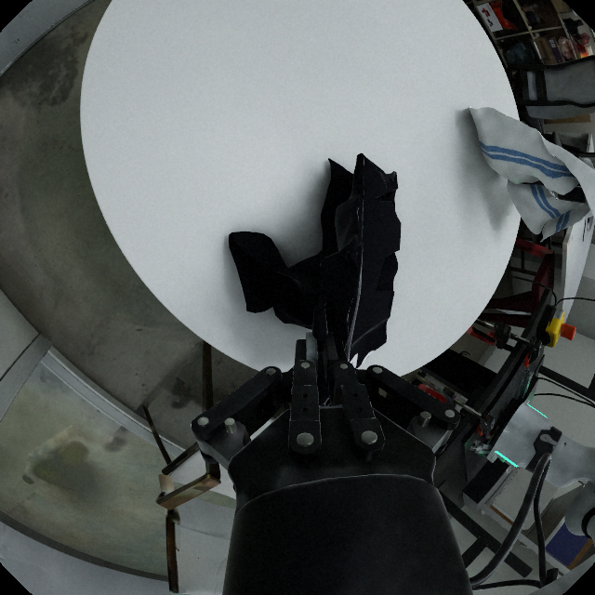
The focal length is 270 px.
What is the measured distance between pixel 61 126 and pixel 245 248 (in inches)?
38.38

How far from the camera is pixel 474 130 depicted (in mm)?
376

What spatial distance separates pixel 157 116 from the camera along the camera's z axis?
0.646 ft

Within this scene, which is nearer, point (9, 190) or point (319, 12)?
point (319, 12)

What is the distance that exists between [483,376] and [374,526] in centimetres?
65.4

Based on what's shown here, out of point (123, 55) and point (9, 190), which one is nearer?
point (123, 55)

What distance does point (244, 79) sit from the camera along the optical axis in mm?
217

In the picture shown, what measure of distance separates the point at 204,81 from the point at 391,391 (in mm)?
306

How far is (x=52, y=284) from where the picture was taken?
70.0 centimetres

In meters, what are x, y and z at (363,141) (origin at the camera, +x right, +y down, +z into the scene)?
(0.080, -0.191, 0.293)

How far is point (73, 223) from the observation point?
68.7 centimetres

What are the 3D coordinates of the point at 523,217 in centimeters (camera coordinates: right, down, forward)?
(46.0, -16.3, 40.7)

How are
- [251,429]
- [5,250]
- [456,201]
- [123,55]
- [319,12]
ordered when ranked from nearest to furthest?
[251,429], [123,55], [319,12], [456,201], [5,250]

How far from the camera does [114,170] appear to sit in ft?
0.645

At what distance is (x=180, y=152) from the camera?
0.718 feet

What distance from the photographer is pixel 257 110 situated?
0.234 m

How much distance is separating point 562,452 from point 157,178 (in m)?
0.839
